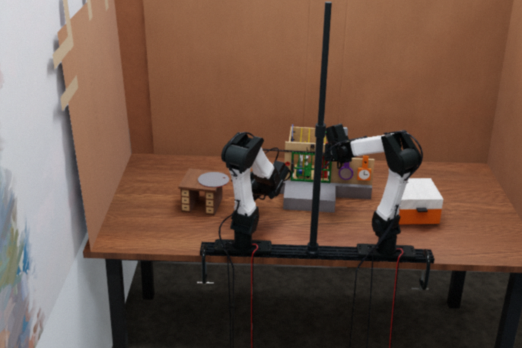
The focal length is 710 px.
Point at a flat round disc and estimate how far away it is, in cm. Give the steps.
Location: (213, 177)
Edges: (198, 179), (228, 179)
Apparent span = 228 - 198 = 30 px
True span ≈ 11.9 cm
Depth = focal length · true span / apparent span = 710 · 11.9 / 30 = 281.6 cm
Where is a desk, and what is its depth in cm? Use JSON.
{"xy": [187, 183], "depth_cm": 270.9}
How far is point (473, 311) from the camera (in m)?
3.38
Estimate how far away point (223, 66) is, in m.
3.01
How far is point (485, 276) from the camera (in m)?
3.63
